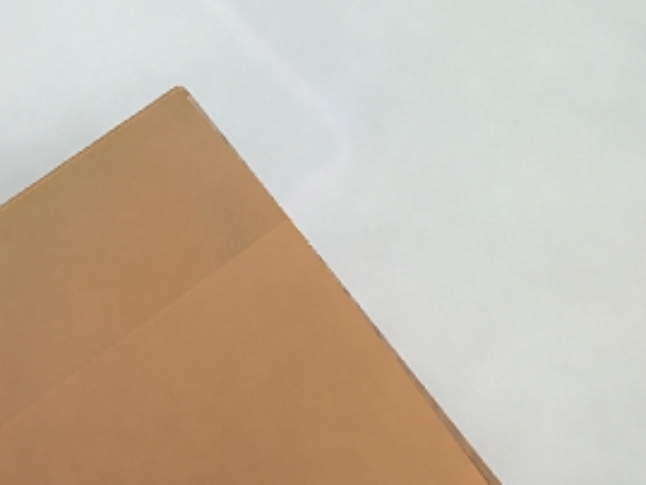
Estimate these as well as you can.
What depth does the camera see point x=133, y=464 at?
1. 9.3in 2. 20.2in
1
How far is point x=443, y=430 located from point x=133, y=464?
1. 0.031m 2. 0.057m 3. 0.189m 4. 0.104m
2
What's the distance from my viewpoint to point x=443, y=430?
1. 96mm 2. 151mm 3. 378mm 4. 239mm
4
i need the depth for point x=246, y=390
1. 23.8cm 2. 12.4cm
1
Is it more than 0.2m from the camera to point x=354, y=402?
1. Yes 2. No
1
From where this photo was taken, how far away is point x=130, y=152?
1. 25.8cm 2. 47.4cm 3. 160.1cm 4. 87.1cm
1
